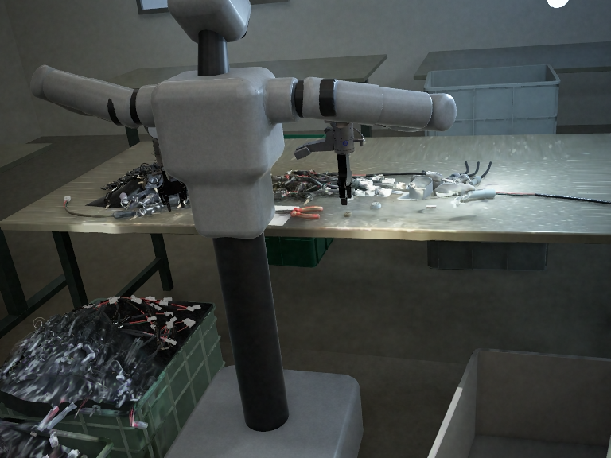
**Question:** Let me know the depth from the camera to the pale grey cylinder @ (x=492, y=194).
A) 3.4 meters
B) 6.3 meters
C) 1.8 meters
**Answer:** C)

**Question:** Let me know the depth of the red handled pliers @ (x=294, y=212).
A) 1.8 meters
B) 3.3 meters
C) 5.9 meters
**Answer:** A)

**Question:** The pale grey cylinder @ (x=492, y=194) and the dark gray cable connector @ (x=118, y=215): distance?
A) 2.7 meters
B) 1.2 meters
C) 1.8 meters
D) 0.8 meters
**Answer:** B)

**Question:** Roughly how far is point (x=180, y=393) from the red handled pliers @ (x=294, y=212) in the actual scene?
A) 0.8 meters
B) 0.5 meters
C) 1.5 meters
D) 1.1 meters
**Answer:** A)

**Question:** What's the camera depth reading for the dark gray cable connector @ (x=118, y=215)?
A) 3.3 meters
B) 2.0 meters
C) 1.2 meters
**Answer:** B)

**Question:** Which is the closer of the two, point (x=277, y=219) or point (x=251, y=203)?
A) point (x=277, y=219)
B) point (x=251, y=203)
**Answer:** B)

